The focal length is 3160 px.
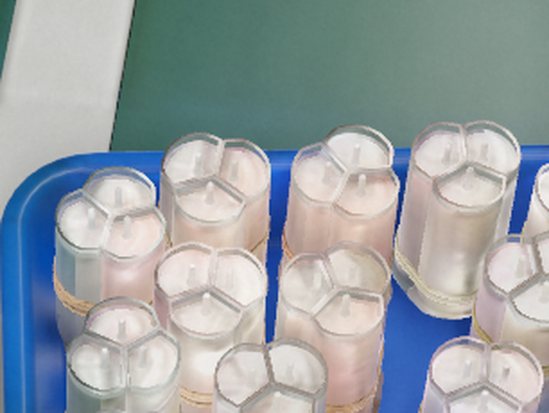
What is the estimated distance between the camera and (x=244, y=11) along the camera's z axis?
3.616 ft

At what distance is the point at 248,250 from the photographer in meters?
1.001

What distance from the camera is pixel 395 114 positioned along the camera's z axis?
1081 mm

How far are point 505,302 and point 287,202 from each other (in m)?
0.102

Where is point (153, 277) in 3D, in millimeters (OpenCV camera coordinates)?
(-38, 22, 978)

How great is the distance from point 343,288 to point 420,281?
6.8cm

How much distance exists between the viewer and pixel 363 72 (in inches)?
42.91

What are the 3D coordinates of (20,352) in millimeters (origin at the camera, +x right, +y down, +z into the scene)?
(-79, 46, 985)

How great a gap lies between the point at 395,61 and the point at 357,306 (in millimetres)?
155

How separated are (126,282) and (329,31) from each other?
165mm

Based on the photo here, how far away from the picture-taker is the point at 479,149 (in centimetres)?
99.5

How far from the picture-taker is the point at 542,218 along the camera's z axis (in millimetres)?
983

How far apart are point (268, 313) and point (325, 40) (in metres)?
0.117

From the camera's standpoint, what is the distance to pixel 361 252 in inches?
38.27

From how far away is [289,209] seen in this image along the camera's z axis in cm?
99.4

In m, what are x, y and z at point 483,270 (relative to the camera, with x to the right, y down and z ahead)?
(0.064, 0.020, 0.970)

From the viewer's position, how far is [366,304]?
96.2 cm
